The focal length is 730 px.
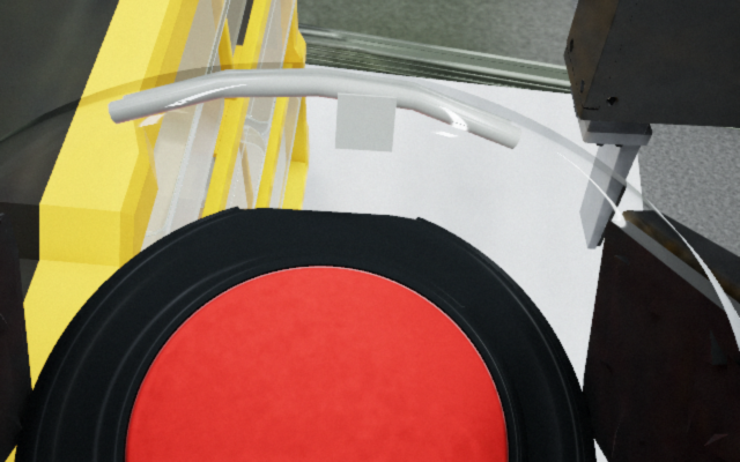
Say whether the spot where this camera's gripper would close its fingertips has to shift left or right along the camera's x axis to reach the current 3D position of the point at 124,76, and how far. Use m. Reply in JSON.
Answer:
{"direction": "left", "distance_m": 0.051}

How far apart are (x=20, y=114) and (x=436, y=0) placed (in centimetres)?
157.3

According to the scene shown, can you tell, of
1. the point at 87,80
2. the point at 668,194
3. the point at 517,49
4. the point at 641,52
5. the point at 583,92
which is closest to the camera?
the point at 87,80

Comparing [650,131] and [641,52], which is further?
[650,131]

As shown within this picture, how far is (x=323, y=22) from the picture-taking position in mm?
1584

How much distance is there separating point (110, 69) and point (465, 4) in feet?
5.138

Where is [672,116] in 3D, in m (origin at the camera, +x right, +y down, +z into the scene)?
(0.117, -0.045, 0.285)

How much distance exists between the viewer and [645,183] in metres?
1.385

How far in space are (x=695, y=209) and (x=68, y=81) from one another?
136.4 centimetres

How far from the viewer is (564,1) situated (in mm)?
1658

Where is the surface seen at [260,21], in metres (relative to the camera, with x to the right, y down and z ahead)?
(-0.048, -0.092, 0.321)

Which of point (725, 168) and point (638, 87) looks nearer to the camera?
point (638, 87)

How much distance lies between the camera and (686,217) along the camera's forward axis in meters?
1.345

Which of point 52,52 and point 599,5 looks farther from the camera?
point 599,5

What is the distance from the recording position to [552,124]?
584mm

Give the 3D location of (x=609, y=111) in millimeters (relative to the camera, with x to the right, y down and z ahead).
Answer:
(93, -46, 284)

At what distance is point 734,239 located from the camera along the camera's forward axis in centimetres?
132.3

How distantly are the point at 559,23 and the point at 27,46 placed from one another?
158.2 cm

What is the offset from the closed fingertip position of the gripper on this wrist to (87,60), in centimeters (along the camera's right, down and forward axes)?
(-6.0, -5.0, 9.3)

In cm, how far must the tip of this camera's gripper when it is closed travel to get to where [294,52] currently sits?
37.4

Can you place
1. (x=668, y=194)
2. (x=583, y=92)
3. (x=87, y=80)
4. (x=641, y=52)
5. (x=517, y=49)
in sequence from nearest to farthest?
(x=87, y=80), (x=641, y=52), (x=583, y=92), (x=668, y=194), (x=517, y=49)

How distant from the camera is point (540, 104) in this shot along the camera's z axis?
59.5 cm

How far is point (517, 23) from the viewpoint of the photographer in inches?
63.42

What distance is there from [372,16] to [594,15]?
4.547 ft

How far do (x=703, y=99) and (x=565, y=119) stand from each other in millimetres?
313

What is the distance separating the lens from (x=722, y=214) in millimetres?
1353
